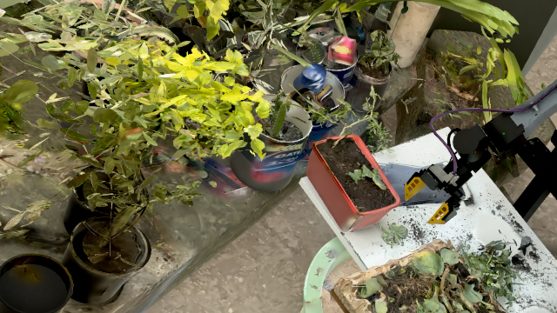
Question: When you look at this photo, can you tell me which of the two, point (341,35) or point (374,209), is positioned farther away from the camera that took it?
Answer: Point (341,35).

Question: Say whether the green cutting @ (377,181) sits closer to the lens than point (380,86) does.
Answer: Yes.

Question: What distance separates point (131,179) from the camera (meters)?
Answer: 2.8 metres.

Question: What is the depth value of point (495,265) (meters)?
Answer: 2.8 metres.

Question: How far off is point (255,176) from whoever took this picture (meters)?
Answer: 3.0 metres.

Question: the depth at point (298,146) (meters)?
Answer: 3.0 metres.

